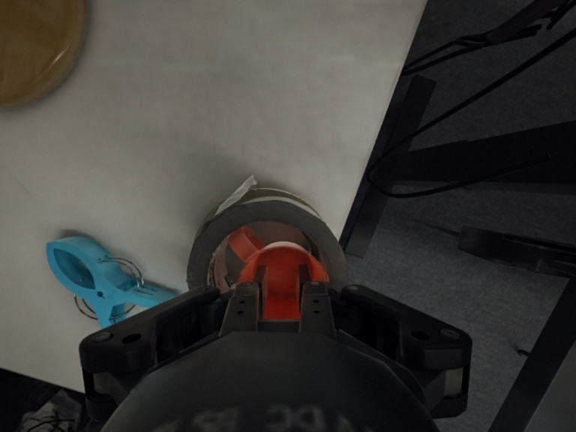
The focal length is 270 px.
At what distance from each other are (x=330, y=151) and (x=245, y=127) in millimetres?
75

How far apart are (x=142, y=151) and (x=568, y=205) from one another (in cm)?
134.2

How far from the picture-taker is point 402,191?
3.180 ft

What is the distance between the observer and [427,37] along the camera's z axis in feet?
2.976

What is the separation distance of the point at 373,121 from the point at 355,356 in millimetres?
216

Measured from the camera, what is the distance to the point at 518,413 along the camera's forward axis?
0.585 feet

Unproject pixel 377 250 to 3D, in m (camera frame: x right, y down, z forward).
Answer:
(0.326, 0.124, 0.995)

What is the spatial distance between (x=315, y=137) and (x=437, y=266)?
0.965 metres

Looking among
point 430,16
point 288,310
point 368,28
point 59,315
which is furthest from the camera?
point 430,16

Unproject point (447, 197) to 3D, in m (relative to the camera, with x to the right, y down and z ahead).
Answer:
(0.566, -0.065, 0.971)

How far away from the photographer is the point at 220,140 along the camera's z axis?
0.233 meters

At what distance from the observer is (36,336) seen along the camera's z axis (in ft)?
0.838

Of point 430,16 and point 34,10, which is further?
point 430,16

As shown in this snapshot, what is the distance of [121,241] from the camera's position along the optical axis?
244mm

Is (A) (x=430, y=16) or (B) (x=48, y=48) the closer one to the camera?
(B) (x=48, y=48)

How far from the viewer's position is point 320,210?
240mm

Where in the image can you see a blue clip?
(107,289)

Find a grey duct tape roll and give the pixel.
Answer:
[212, 259]

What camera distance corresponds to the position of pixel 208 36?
22.3 cm
